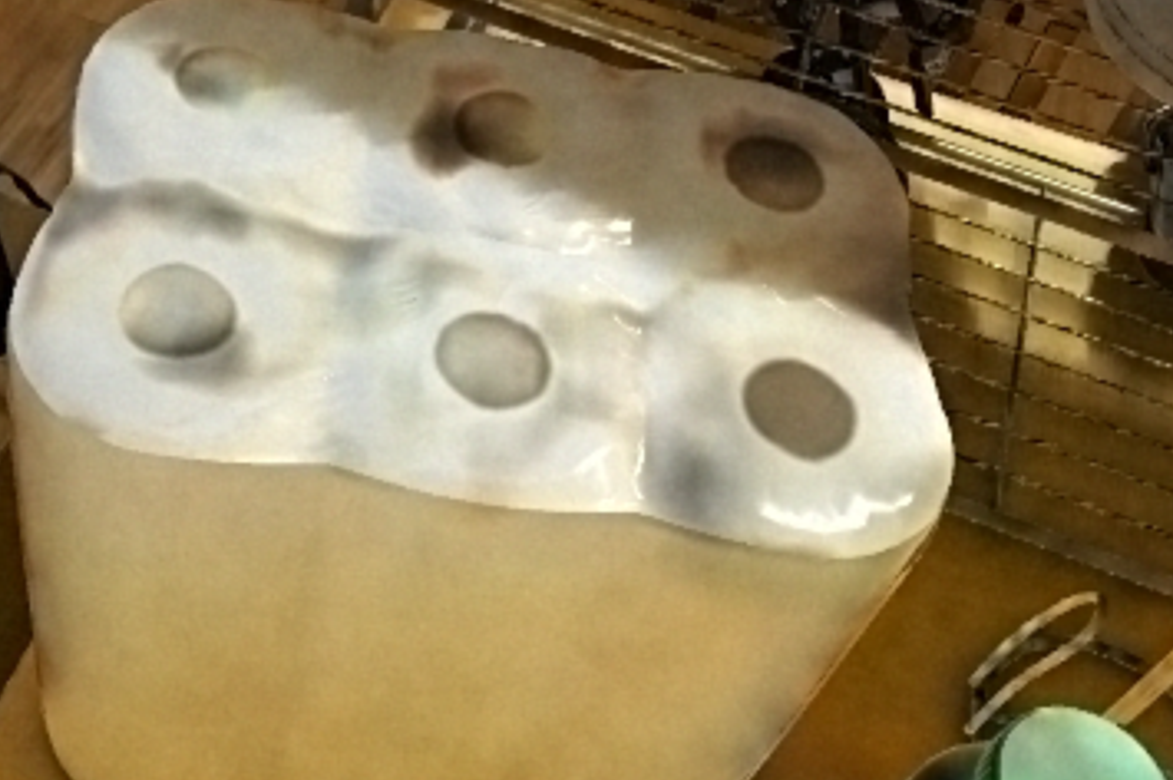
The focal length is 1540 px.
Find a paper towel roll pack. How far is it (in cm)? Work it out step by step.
Pixel: (398, 295)
Edges: (7, 371), (935, 532)
Apparent size = √((935 − 7)² + (532 − 371)²) = 942 px
Real size ≈ 29.4 cm
Distance from the camera = focal length × real size ÷ apparent size = 1540 × 29.4 ÷ 942 = 48.1 cm
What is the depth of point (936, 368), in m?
0.928
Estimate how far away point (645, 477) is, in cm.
48.5
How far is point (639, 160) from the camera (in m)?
0.570
